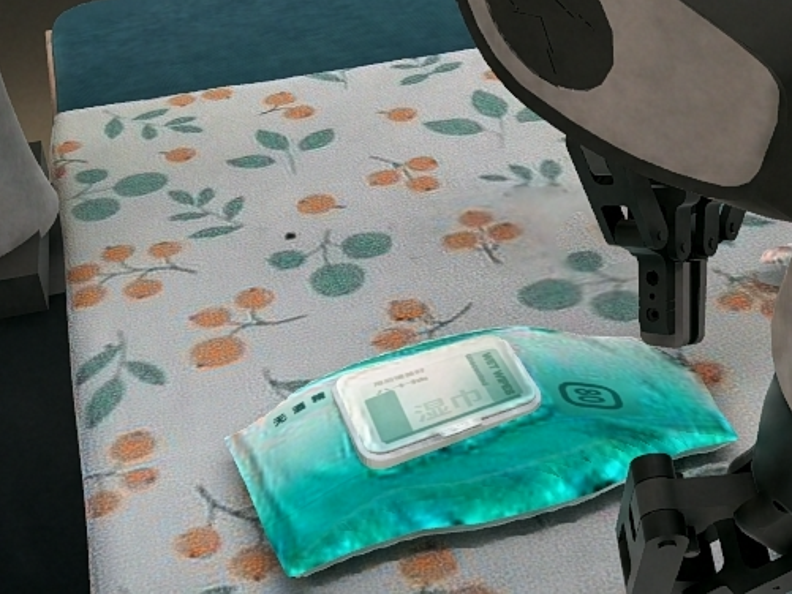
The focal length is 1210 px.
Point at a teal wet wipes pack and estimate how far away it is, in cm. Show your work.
Location: (467, 413)
Edge pixels: (248, 489), (696, 371)
Apparent size = √((696 − 248)² + (489 − 371)²) = 463 px
True size ≈ 22.6 cm
Depth = focal length × true size / apparent size = 1210 × 22.6 / 463 = 59.1 cm
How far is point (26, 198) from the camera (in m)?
0.730
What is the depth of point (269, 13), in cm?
108.2
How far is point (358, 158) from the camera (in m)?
0.840
